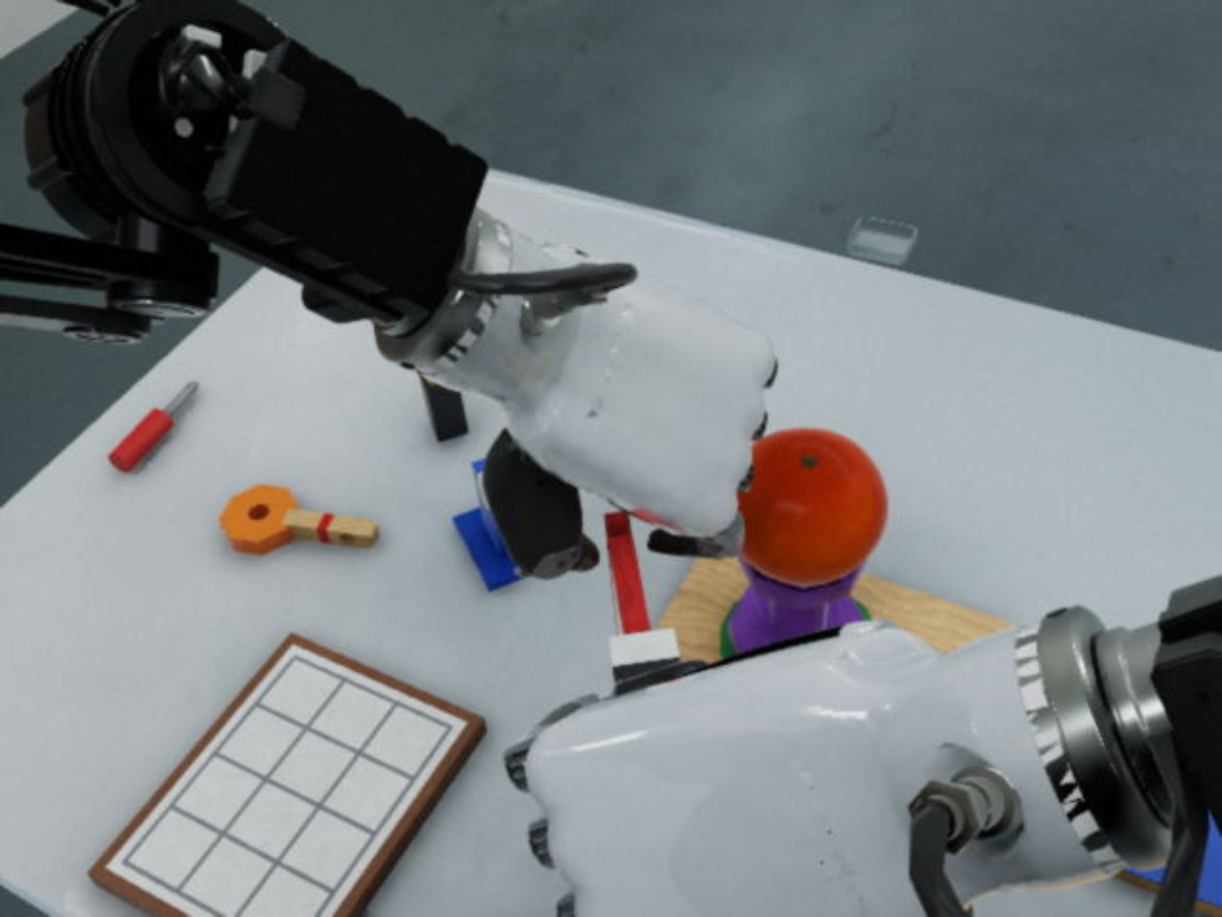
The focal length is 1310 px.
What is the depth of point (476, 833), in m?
0.607
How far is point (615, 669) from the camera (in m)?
0.458
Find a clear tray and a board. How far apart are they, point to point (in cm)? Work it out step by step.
Clear tray: at (873, 232), depth ≈ 202.9 cm
Board: at (237, 824), depth ≈ 60.5 cm
Gap in the image plane ≈ 78.0 cm
Depth gap = 202.9 - 60.5 = 142.4 cm
Total distance = sqrt(gap in the image plane^2 + depth gap^2) = sqrt(78.0^2 + 142.4^2) = 162.4 cm
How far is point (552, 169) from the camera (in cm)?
221.8
